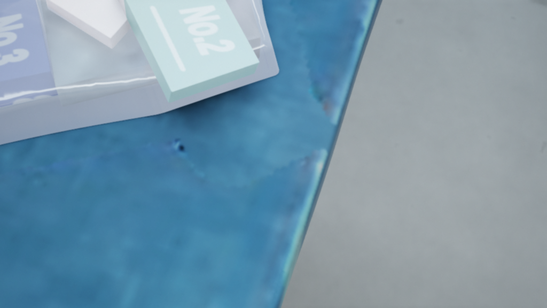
For this image, determine the depth of the point at [179, 72]. Report lengths in cm.
38.9
From this vantage point, how far off is the point at [198, 5] (cm)?
40.9
The point at [198, 5] and the point at [162, 9]: distance (cm)?
1.9
What's the distance from my viewpoint to the point at [143, 15] (cm)?
39.8
Let me know the depth of the point at [162, 9]. Report lengths in cm.
40.3
